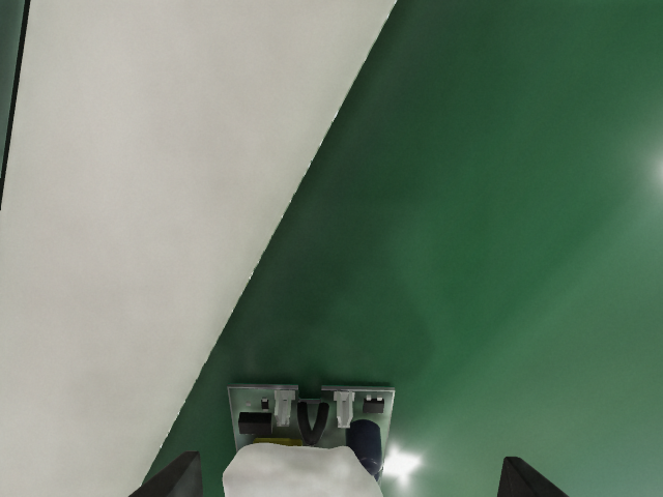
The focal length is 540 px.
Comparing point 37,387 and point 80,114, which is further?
point 37,387

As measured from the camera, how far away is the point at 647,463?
5.56 inches

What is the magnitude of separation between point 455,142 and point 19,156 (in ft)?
0.219

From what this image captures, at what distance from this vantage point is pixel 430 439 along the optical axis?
135mm

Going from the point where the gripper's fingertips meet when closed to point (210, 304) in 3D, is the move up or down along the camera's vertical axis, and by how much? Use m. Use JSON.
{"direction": "up", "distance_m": 0.036}

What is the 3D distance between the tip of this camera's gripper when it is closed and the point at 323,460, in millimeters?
7

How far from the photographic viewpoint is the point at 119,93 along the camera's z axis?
76 millimetres

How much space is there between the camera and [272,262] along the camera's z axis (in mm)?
101

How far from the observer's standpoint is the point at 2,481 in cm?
13.8

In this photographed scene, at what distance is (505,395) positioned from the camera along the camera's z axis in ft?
0.409

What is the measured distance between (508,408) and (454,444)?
0.060 feet

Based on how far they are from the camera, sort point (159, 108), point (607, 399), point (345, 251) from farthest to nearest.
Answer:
point (607, 399)
point (345, 251)
point (159, 108)

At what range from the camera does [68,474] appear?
136 millimetres

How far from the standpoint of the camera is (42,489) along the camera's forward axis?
140 mm

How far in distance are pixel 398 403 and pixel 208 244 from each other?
6.2 centimetres

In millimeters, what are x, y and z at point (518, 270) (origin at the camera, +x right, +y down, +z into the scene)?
(35, 4, 102)

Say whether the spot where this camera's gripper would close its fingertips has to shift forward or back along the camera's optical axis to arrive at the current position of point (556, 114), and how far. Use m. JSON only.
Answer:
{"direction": "back", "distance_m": 0.027}

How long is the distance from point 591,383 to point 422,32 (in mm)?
88

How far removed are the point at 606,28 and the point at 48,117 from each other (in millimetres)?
80

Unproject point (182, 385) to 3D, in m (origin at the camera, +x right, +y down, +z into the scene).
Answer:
(-0.031, 0.029, 0.114)

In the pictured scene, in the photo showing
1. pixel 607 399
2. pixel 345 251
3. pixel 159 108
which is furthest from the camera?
pixel 607 399

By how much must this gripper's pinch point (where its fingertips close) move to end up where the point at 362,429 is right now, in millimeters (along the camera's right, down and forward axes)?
(3, -6, 14)

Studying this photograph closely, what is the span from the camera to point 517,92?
0.081m

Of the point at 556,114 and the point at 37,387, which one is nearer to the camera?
the point at 556,114

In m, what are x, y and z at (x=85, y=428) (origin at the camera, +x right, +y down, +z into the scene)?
(-0.056, 0.041, 0.124)
